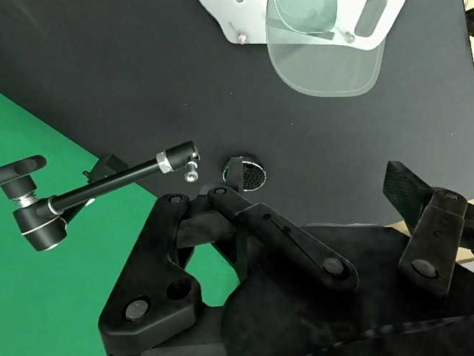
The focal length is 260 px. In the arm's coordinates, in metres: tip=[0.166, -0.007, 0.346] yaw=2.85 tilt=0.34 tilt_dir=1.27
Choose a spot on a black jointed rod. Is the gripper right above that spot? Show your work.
Black jointed rod: at (50, 212)
Going straight down, the gripper lands at: (285, 36)
Gap right in the image ≈ -0.294 m
Gap up in the image ≈ -0.156 m
Image right, in the arm's axes = (cos(yaw), sin(yaw)) = (cos(2.85), sin(2.85)) = (-0.958, 0.287)
Image up, in the arm's axes = (-sin(yaw), cos(yaw)) = (-0.287, -0.958)
Move = gap right × image right + gap up × image up = -0.294 × (-0.958, 0.287) + (-0.156) × (-0.287, -0.958) = (0.326, 0.065) m
Goal = tip + move = (0.166, -0.007) + (0.326, 0.065) = (0.492, 0.058) m
Distance to move = √(0.326² + 0.065²) = 0.332 m
Lined up (within 0.02 m)? 0.332 ≥ 0.02, so no
